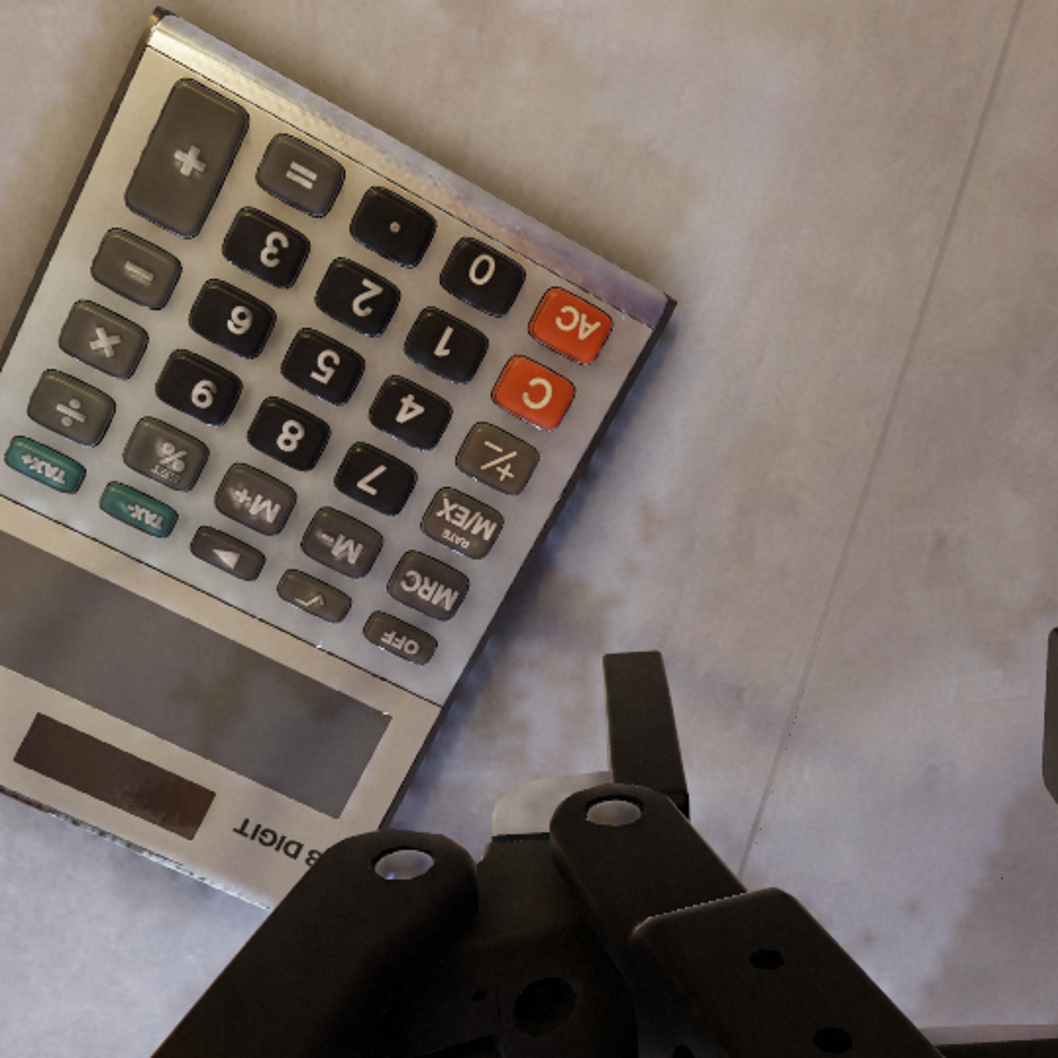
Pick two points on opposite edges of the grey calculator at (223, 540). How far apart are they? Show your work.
Actual span ≈ 13.9 cm
Edges: (80, 828), (418, 151)
Apparent span = sqrt((418 - 80)^2 + (828 - 151)^2) = 757 px
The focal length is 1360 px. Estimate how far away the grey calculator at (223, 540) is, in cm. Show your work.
Depth = focal length * actual span / apparent span = 1360 * 13.9 / 757 = 25.0 cm
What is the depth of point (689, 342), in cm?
25.9
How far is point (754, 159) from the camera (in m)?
0.249
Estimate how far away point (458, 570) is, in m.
0.256
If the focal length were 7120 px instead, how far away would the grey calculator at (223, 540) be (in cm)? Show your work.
Depth = focal length * actual span / apparent span = 7120 * 13.9 / 757 = 130.7 cm
